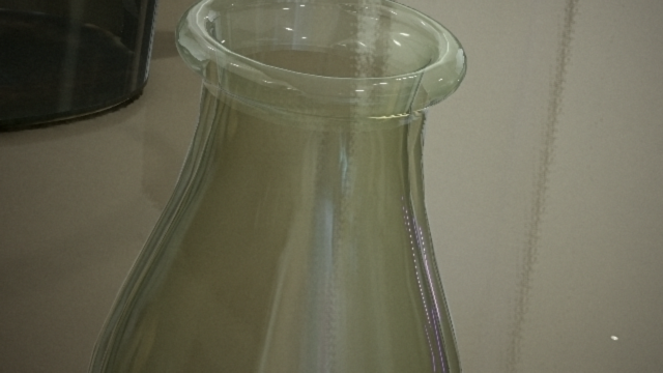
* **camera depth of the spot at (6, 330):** 72.2 cm
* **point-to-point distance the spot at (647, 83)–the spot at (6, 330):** 32.7 cm
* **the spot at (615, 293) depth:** 79.2 cm
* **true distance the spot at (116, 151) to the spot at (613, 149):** 17.7 cm
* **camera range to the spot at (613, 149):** 89.9 cm
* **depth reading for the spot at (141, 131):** 86.3 cm
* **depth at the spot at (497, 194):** 85.1 cm
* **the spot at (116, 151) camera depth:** 84.5 cm
